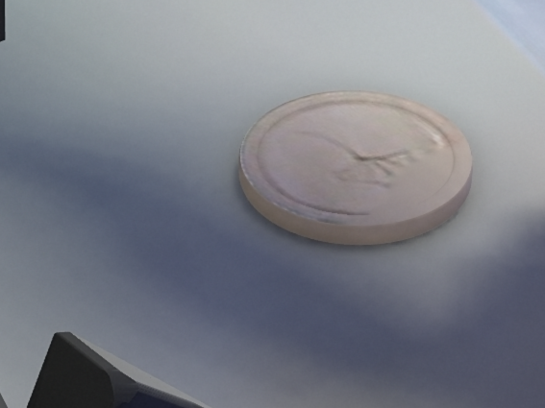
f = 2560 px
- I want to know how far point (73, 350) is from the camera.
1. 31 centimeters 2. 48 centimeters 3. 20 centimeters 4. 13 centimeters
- 2.
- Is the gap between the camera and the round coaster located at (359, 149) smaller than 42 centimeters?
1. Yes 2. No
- 2.
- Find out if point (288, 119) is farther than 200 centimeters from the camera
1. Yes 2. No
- 2.
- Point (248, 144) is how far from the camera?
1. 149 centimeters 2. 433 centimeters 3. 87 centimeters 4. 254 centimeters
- 3.
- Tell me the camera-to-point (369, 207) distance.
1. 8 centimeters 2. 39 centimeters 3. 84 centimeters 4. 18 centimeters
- 3.
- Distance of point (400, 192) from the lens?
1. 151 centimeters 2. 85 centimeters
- 2.
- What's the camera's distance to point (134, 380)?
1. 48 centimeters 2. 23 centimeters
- 1.
